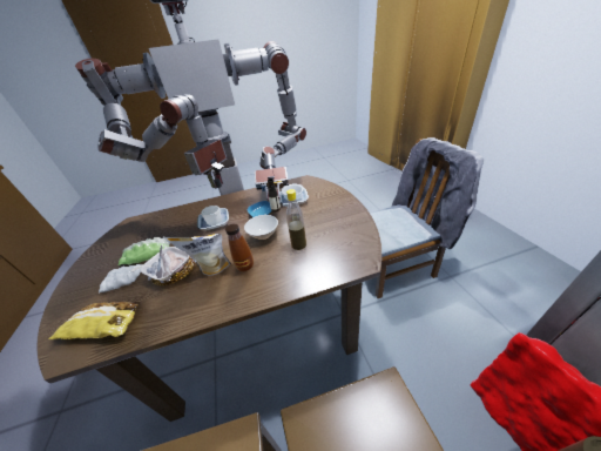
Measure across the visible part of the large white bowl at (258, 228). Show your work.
Actual span ≈ 14.0 cm
Edges: (244, 227), (276, 227)
Span in the image = 276 - 244 = 32 px
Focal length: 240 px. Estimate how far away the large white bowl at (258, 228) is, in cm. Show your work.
Distance from the camera = focal length * actual span / span in the image = 240 * 14.0 / 32 = 105.0 cm
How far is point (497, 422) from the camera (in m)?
1.04
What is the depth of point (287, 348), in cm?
140.4
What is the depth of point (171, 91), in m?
1.08
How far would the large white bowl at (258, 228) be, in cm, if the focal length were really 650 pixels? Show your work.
Distance from the camera = focal length * actual span / span in the image = 650 * 14.0 / 32 = 284.4 cm
